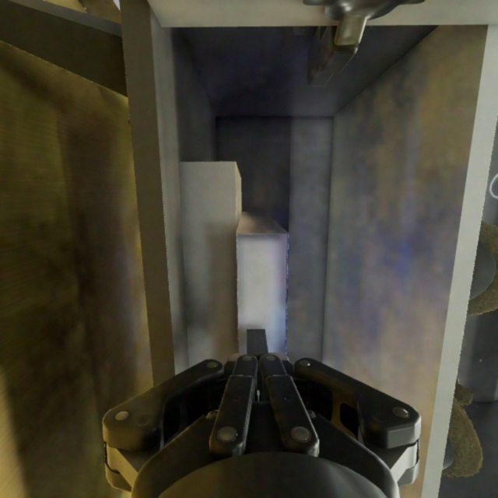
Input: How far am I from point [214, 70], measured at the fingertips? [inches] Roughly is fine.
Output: 10
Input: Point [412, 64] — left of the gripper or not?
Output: nope
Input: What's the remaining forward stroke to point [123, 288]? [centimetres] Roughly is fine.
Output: 19
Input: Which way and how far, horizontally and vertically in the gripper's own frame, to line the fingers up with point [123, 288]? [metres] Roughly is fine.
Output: left: 0.18, down: 0.01
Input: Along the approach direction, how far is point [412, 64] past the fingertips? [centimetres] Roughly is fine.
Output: 6
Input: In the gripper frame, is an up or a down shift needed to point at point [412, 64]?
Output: up
